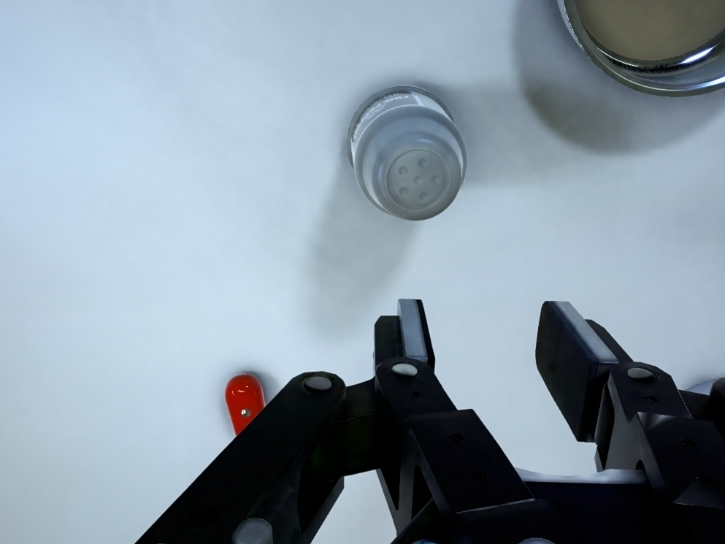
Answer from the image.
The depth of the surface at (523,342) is 11.3 in.
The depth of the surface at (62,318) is 11.0 in.
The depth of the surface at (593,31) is 9.2 in.
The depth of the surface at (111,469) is 12.3 in.
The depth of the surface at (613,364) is 5.1 in.
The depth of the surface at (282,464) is 3.8 in.
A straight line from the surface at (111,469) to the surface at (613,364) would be 10.9 in long.
